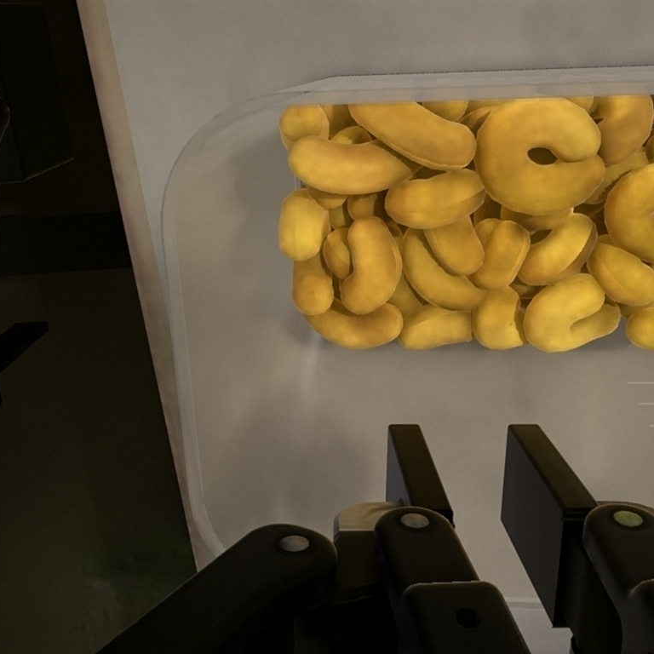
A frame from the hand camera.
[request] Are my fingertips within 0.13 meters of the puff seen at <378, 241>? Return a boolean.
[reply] True
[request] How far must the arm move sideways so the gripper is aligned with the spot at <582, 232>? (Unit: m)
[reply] 0.051 meters to the right
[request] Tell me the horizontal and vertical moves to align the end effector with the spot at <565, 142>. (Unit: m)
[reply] 0.040 meters to the right and 0.061 meters up
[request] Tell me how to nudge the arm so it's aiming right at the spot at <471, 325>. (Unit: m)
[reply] 0.022 meters to the right and 0.001 meters up
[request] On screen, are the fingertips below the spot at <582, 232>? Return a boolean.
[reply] True
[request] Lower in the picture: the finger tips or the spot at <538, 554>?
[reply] The spot at <538, 554>
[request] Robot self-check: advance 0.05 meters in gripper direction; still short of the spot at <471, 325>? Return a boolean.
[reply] True
